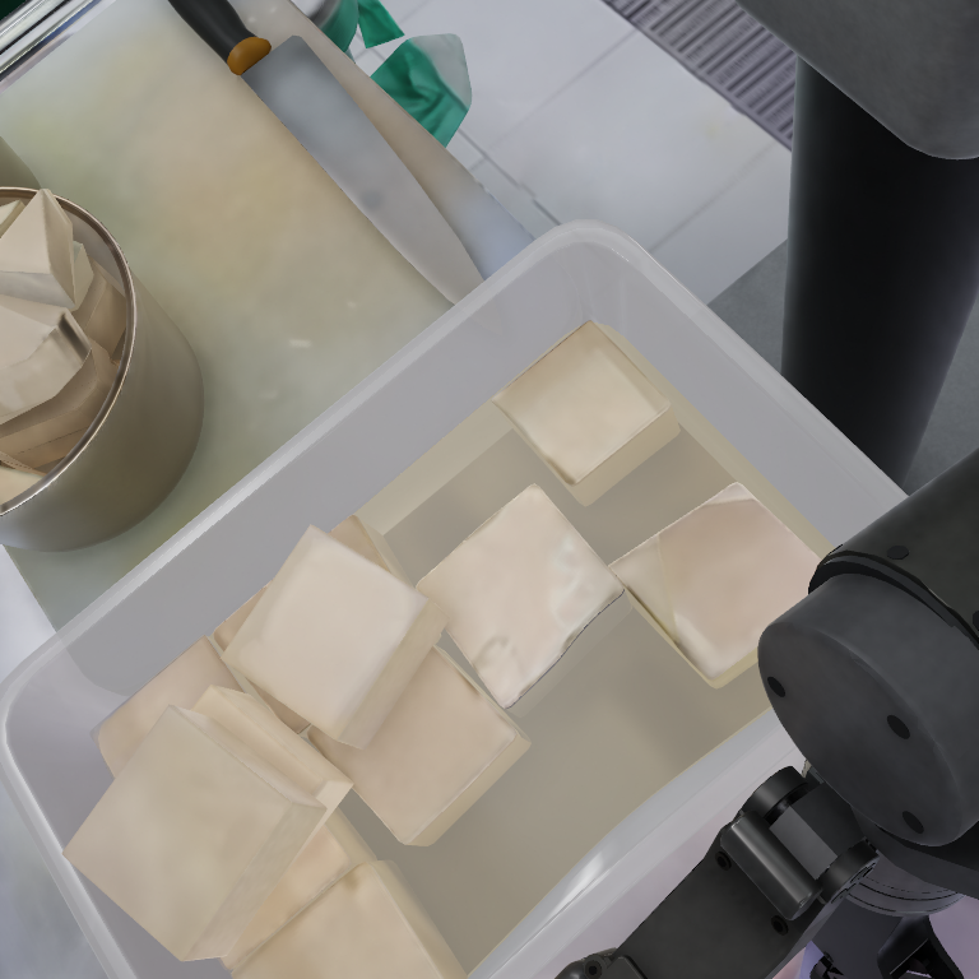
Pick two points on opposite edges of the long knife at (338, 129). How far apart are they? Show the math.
True span ≈ 4.0 cm
Edges: (311, 155), (360, 109)
Apparent span = √((360 - 311)² + (155 - 109)²) = 67 px
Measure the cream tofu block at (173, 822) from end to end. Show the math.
True span ≈ 7.9 cm
Edges: (114, 780), (270, 892)
Apparent span = √((270 - 114)² + (892 - 780)²) = 192 px
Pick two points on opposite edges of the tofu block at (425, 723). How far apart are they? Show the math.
True span ≈ 7.2 cm
Edges: (354, 790), (469, 682)
Apparent span = √((469 - 354)² + (790 - 682)²) = 158 px
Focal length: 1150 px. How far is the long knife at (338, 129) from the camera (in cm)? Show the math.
Distance from the camera = focal length · true span / apparent span = 1150 · 4.0 / 67 = 68.7 cm
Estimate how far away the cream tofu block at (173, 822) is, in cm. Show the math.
Distance from the camera = focal length · true span / apparent span = 1150 · 7.9 / 192 = 47.3 cm
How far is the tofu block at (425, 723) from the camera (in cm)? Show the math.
Distance from the camera = focal length · true span / apparent span = 1150 · 7.2 / 158 = 52.4 cm
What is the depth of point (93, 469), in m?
0.546
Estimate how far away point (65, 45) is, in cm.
75.5
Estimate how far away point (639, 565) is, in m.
0.535
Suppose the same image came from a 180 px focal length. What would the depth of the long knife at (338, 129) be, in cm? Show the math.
Distance from the camera = focal length · true span / apparent span = 180 · 4.0 / 67 = 10.7 cm
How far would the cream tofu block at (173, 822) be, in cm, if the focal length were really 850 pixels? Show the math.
Distance from the camera = focal length · true span / apparent span = 850 · 7.9 / 192 = 35.0 cm
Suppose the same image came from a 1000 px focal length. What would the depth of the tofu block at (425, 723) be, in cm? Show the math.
Distance from the camera = focal length · true span / apparent span = 1000 · 7.2 / 158 = 45.6 cm
